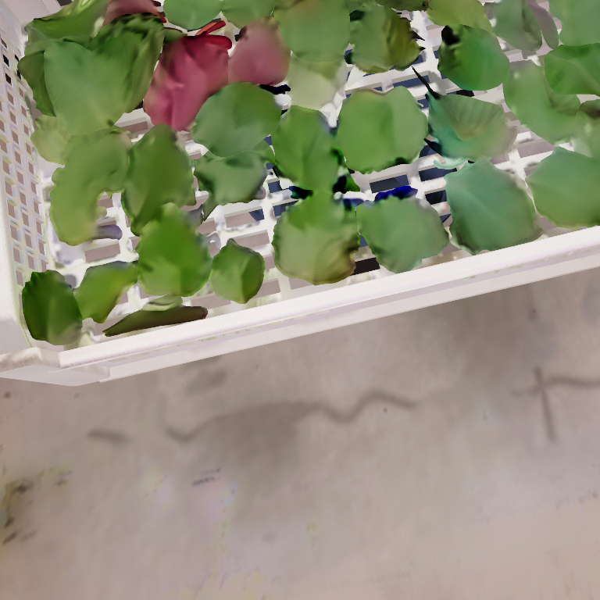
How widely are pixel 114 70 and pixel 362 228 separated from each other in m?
0.27

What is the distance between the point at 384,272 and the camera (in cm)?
46.7

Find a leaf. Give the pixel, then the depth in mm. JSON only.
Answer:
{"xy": [387, 226], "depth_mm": 463}

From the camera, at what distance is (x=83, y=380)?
1.548ft

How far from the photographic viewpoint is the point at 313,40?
1.642ft

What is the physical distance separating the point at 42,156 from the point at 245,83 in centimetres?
19.2

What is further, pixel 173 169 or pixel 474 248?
pixel 173 169

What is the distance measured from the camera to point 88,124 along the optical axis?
49.0 cm

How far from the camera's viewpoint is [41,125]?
0.51m

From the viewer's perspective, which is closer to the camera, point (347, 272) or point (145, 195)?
point (347, 272)

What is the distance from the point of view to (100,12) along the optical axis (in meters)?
0.52

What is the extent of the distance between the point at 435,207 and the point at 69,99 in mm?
334

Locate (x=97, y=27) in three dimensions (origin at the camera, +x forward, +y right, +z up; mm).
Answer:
(523, -190, 255)

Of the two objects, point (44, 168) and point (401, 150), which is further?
point (44, 168)

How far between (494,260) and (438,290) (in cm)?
8.9

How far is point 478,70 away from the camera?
468 millimetres

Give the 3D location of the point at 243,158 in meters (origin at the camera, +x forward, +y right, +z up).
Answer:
(0.479, -0.049, 0.122)

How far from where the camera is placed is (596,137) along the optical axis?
1.538ft
